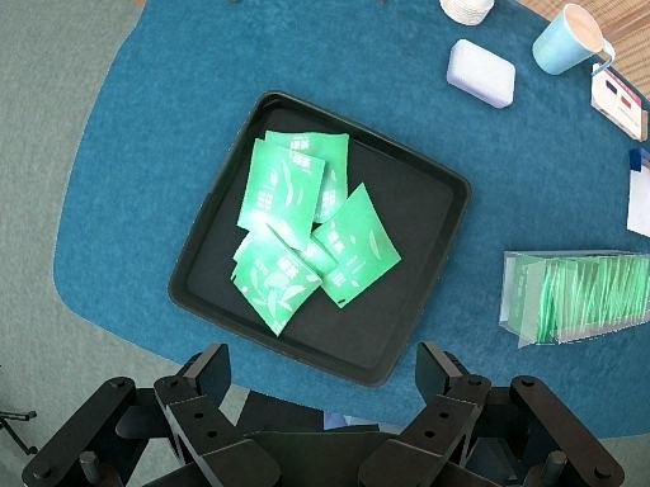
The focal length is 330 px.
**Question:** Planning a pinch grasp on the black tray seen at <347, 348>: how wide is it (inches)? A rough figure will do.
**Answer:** 11 in

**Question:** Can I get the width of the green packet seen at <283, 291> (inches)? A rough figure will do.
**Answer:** 4 in

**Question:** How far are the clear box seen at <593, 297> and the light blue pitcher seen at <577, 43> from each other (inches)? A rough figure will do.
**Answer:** 13 in

